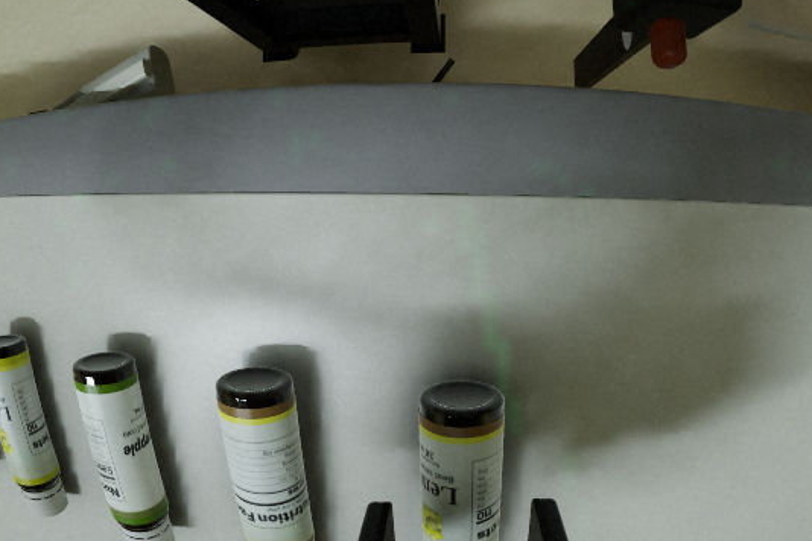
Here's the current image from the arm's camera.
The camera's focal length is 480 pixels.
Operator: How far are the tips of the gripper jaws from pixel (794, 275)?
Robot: 13.2 centimeters in a straight line.
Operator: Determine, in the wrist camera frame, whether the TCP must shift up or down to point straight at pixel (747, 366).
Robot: Up, as the camera sees it.
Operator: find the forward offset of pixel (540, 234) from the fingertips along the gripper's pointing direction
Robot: About 2.6 centimeters, forward only.
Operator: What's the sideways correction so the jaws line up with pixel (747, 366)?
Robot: That's 9.6 centimeters to the right.
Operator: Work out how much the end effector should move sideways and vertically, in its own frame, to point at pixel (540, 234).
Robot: The in-plane displacement from the gripper axis to pixel (540, 234) amounts to 2.2 centimeters to the right and 7.8 centimeters up.
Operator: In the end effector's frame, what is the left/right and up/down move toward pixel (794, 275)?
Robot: It's 11.3 centimeters to the right and 6.3 centimeters up in the gripper's frame.
